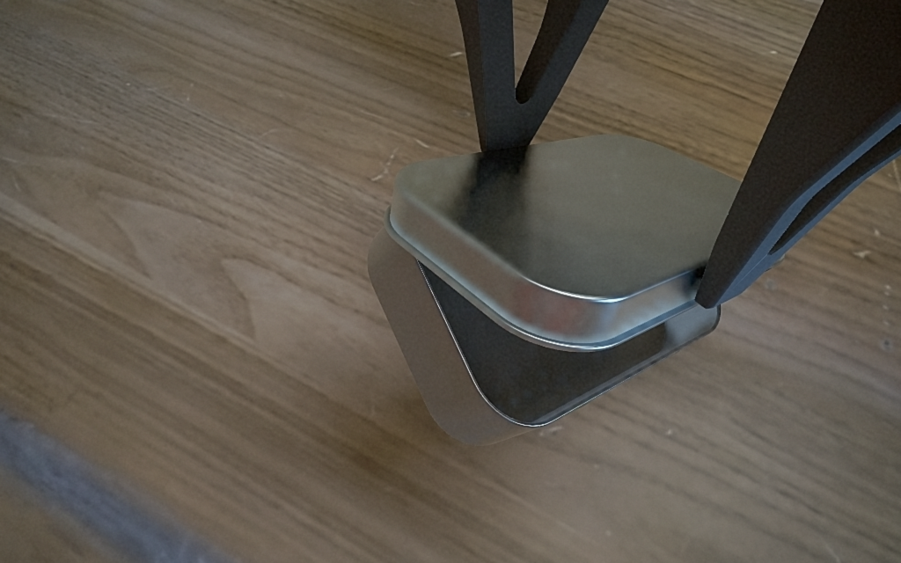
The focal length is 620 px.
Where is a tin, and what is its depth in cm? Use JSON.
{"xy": [468, 289], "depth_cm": 11.7}
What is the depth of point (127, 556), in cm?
22.0
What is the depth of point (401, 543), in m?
0.216
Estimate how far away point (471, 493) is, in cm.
22.1
